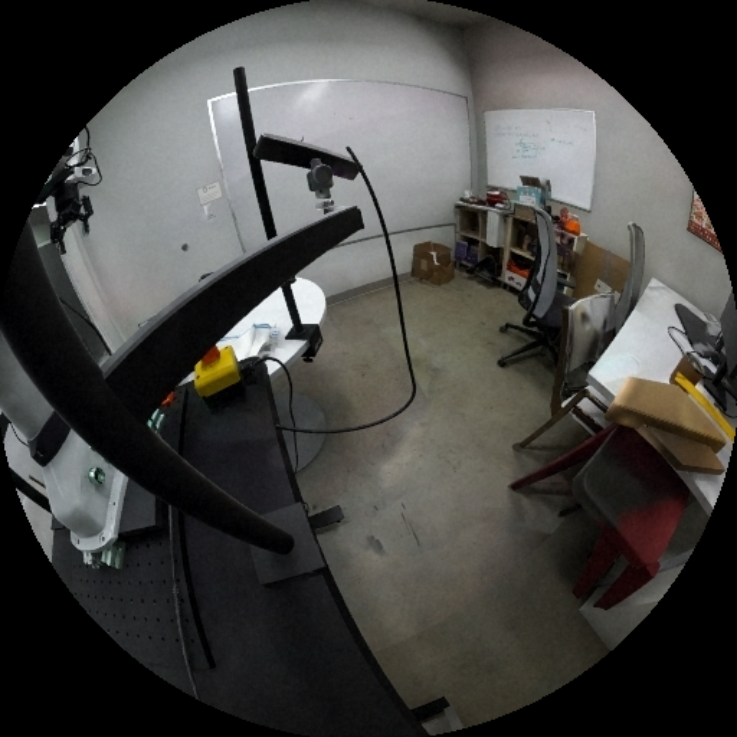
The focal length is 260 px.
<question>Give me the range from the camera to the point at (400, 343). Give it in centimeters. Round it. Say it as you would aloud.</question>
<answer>one hundred eighty centimetres</answer>
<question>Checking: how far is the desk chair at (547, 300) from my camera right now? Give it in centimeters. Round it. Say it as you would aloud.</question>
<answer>one hundred ten centimetres</answer>
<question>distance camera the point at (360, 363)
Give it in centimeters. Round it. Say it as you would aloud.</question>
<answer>one hundred sixty-nine centimetres</answer>
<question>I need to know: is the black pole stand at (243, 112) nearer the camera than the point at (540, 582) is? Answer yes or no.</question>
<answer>yes</answer>
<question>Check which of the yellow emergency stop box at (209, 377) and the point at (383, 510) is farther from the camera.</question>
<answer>the point at (383, 510)</answer>
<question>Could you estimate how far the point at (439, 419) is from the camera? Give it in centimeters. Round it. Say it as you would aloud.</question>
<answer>one hundred twenty-nine centimetres</answer>
